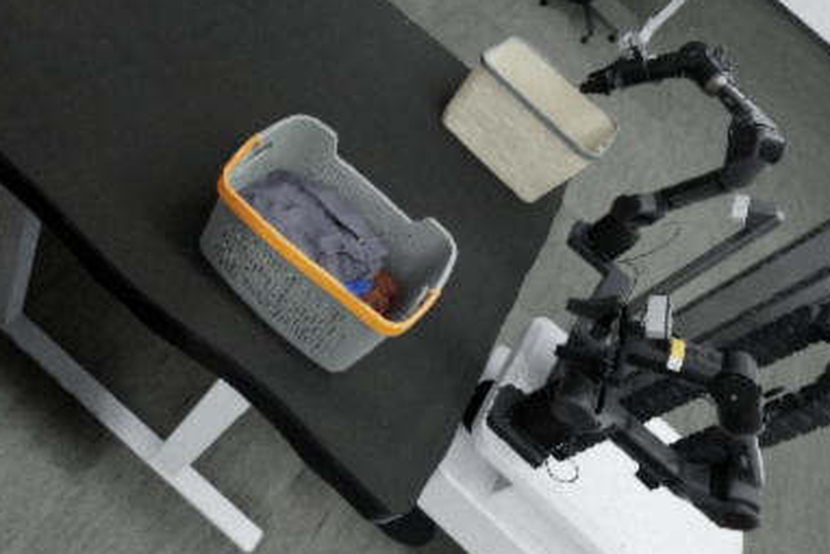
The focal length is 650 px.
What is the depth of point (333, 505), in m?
1.77
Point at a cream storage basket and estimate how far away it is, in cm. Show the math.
Pixel: (533, 127)
Edges: (473, 68), (579, 170)
Size in pixels = √((579 - 473)² + (170 - 68)²) = 147 px
Real size ≈ 33.8 cm
Depth = focal length × real size / size in pixels = 650 × 33.8 / 147 = 149.5 cm
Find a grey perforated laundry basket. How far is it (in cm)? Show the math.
Pixel: (361, 337)
Edges: (228, 164), (412, 325)
Size in pixels = √((412 - 228)² + (325 - 164)²) = 244 px
Real size ≈ 36.8 cm
Depth = focal length × real size / size in pixels = 650 × 36.8 / 244 = 98.0 cm
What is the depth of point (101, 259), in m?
1.02
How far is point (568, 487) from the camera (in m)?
1.38
